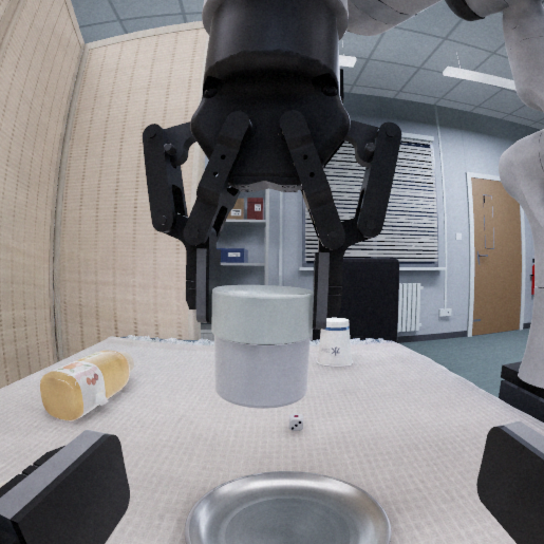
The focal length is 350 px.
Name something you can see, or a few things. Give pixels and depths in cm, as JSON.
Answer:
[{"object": "silver metal plate", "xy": [224, 531], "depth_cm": 19.5}, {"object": "white container", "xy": [332, 349], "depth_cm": 61.7}, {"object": "amber juice bottle", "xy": [78, 394], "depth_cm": 33.8}]

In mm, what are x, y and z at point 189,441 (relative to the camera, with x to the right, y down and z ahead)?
(-89, 182, 335)

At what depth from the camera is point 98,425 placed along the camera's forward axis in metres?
0.343

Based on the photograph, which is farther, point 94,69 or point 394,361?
point 94,69

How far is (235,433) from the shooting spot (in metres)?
0.359

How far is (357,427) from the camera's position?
1.208ft

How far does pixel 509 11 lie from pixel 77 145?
1134 mm

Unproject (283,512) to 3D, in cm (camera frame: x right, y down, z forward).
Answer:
(0.7, 18.4, 22.0)

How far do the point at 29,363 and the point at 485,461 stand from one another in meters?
0.957

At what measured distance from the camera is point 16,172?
2.048 ft

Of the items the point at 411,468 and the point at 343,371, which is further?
the point at 343,371

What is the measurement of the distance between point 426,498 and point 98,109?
3.816 ft

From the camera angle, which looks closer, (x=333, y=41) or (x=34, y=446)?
(x=333, y=41)

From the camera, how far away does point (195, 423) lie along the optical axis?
14.96 inches

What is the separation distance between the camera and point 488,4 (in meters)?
0.357

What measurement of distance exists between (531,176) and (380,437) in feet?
1.385

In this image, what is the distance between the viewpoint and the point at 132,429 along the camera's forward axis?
1.135 feet

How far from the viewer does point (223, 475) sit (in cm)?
27.3
